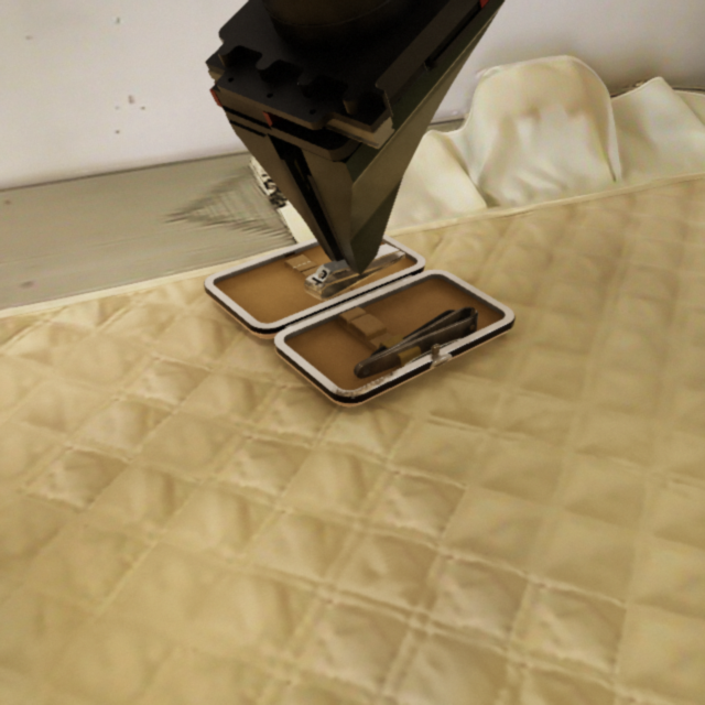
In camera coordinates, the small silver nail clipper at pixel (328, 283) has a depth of 35.3 cm.
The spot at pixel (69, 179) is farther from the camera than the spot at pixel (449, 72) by 25.8 cm.
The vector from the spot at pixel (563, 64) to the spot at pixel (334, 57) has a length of 37.4 cm.
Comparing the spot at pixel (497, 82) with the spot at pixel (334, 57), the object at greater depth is the spot at pixel (497, 82).
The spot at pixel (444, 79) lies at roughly 31.5 cm from the camera.
